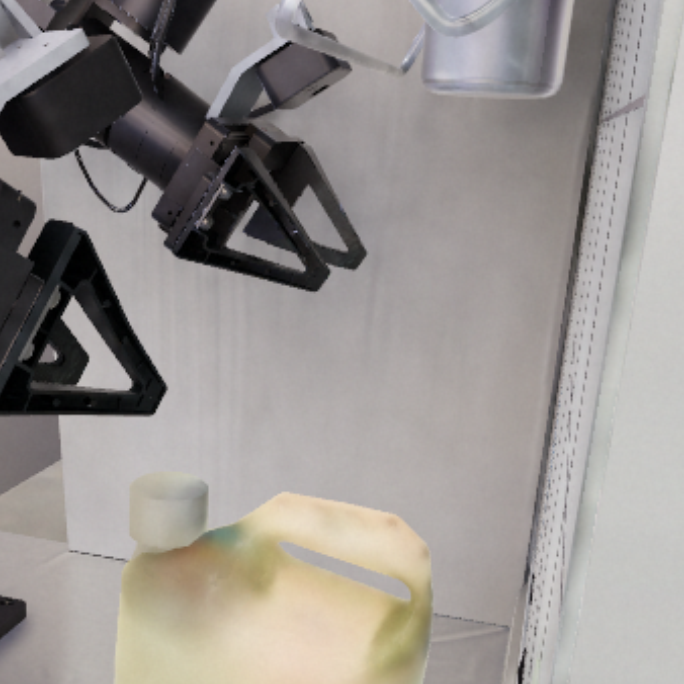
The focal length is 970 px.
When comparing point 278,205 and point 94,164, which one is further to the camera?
point 94,164

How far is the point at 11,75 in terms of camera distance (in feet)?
1.020

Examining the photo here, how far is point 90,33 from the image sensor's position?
1.868 feet

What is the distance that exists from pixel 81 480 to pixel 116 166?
0.903ft

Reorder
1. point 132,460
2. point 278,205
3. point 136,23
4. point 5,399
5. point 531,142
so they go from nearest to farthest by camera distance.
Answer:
point 5,399 → point 278,205 → point 136,23 → point 531,142 → point 132,460

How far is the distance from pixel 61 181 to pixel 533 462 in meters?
0.428

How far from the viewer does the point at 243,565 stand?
418 mm

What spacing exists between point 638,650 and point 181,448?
26.56 inches

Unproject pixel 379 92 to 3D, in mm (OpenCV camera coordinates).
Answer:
(24, -171, 703)

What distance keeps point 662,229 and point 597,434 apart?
32mm

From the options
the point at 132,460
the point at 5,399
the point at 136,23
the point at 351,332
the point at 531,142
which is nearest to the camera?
the point at 5,399

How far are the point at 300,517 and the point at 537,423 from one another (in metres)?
0.361

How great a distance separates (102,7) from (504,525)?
1.539ft

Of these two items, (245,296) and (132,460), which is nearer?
(245,296)

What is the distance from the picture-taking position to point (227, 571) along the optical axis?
414mm

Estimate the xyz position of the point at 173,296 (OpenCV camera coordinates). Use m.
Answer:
(-0.136, -0.036, 0.775)

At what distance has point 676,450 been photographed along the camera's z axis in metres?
0.155

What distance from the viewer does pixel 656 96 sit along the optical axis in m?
0.145

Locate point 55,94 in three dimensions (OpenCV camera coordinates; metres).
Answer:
(-0.093, -0.080, 0.320)

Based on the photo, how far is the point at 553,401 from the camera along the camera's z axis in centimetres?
72.9

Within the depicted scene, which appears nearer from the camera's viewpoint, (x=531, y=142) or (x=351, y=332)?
(x=531, y=142)

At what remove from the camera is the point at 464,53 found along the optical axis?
0.555m

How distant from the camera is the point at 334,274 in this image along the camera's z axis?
2.435ft
